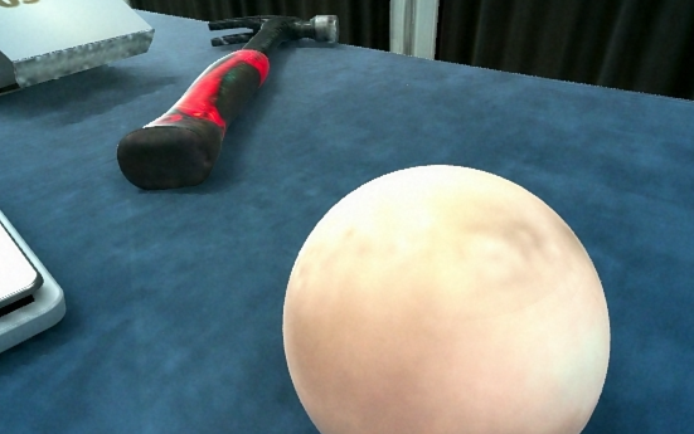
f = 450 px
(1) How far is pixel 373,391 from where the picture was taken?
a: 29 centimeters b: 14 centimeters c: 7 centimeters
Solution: c
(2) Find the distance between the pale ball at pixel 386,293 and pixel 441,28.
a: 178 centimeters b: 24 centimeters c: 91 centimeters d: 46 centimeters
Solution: d
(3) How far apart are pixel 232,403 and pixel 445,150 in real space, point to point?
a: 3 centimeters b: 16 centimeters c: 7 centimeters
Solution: b
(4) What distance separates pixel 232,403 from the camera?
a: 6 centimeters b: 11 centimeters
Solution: b
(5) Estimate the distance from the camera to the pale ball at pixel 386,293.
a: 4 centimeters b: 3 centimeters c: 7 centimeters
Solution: c
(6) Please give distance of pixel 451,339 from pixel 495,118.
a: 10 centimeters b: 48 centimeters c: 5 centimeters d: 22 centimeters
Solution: d
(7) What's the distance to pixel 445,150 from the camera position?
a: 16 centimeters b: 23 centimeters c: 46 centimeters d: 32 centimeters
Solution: b
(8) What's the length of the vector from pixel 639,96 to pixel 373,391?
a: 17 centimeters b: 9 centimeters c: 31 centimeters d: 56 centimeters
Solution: c
